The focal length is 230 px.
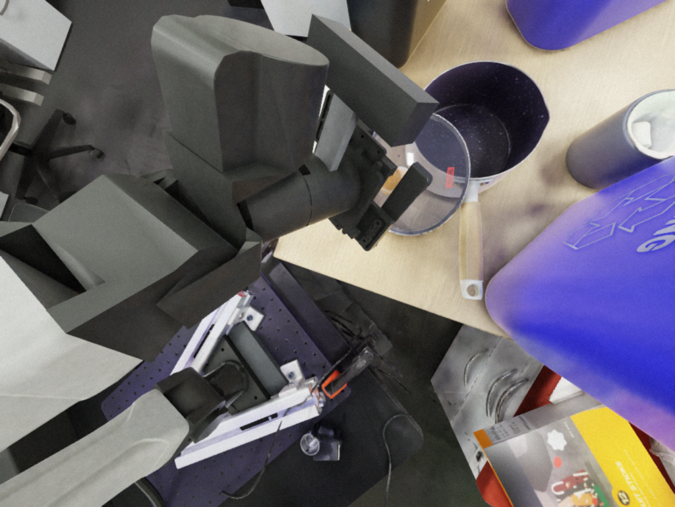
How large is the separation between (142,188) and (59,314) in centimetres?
6.6

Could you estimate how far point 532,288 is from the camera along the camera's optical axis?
223mm

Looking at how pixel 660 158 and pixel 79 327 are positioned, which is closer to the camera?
pixel 79 327

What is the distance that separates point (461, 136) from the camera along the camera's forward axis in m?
0.270

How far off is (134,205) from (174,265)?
0.123 ft

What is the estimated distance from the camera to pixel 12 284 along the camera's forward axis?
0.251 ft

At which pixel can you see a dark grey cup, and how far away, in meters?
(601,144), 0.290 meters

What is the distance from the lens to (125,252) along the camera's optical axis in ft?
0.308

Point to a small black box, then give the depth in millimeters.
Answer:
[335,441], 369 millimeters

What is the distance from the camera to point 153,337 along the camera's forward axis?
0.360 ft

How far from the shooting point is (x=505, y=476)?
1.449 ft

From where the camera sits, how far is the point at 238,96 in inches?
3.47

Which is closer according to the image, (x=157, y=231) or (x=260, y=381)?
(x=157, y=231)

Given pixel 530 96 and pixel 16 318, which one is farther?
pixel 530 96

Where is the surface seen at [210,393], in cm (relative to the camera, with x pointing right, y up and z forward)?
(-16.4, -18.0, 29.3)

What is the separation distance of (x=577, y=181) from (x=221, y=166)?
476mm

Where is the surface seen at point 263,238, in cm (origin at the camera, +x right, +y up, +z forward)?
(-5.0, 1.0, 15.4)

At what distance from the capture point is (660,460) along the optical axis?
43.2 centimetres

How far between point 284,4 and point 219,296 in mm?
1620
